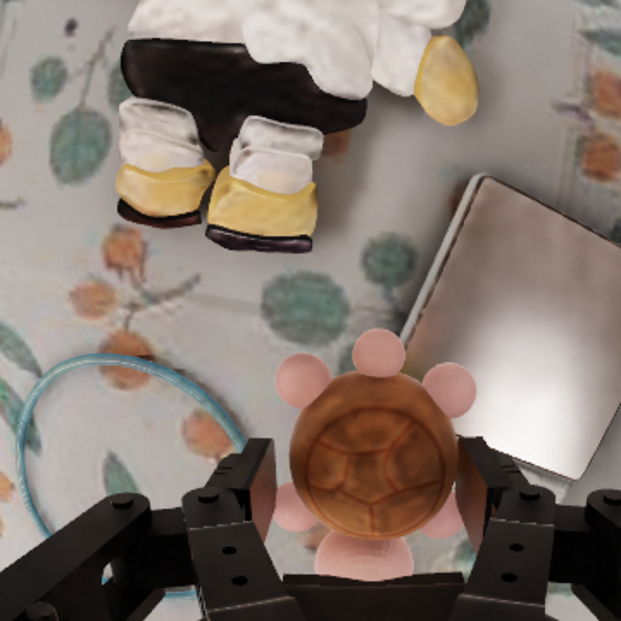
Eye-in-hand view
What's the length of the vector from the toy turtle seen at x=387, y=420 to point x=487, y=608? Measure in inches. Just the number. -> 3.0
For this image, determine the depth of the toy turtle seen at x=387, y=420. Measure in inches. Just the number. -> 5.2
Tell me how far into the scene the blue ring seen at x=232, y=433 sits, measured from the camera. Measure in inches. Just the number. -> 8.7
